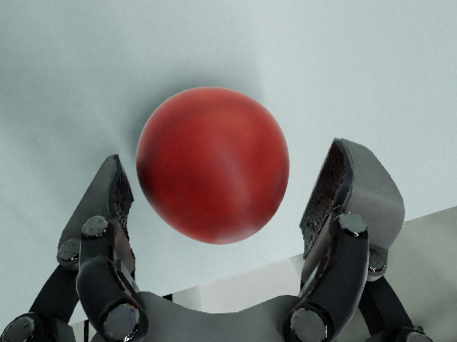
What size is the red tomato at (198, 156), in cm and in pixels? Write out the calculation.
Physical size ≈ 6.7 cm
Edge pixels: (143, 129), (282, 198)
Size in the image = sqrt((282 - 143)^2 + (198 - 129)^2) = 155 px
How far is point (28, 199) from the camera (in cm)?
15.8
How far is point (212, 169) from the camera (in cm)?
9.4
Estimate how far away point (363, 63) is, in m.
0.148
